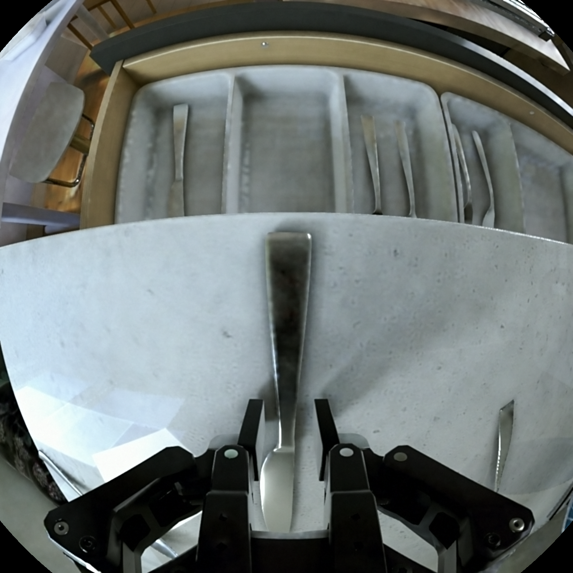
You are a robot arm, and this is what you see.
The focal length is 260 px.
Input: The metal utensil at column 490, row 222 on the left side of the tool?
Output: Nope.
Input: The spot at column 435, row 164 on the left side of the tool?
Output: Nope.
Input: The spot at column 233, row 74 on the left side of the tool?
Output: Yep.
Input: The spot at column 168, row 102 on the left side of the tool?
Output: Yep.
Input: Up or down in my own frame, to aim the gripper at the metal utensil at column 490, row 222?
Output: Up.
